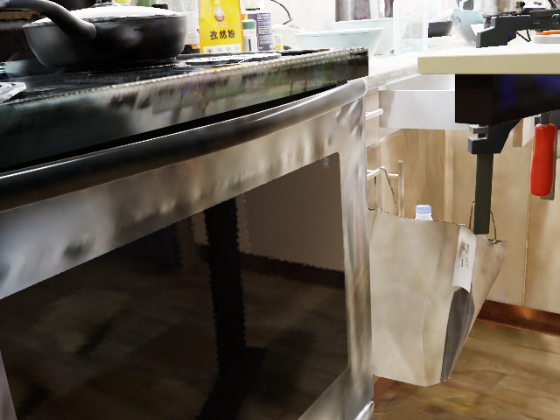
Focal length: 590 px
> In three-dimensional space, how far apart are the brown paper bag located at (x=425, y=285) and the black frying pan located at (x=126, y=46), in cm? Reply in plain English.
Roughly 71.3 cm.
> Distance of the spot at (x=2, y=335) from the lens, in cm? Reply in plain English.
About 46.6 cm from the camera.
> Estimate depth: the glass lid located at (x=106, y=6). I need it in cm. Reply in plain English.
Roughly 94.4 cm.
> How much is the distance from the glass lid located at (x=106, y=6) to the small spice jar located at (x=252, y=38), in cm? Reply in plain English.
Around 43.9 cm.
